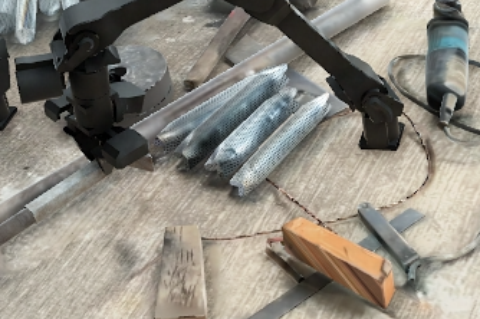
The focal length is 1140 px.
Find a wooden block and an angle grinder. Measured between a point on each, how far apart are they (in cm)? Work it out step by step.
Wooden block: pixel (180, 244), depth ≈ 168.4 cm
Angle grinder: pixel (441, 74), depth ≈ 184.8 cm
Gap across the image ≈ 49.1 cm
Depth gap = 184.8 - 168.4 = 16.4 cm
Distance = sqrt(gap across the image^2 + depth gap^2) = sqrt(49.1^2 + 16.4^2) = 51.8 cm
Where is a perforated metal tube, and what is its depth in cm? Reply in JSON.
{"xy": [220, 128], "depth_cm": 187.9}
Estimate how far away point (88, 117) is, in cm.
165.7
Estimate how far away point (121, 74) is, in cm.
207.0
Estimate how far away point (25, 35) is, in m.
2.326
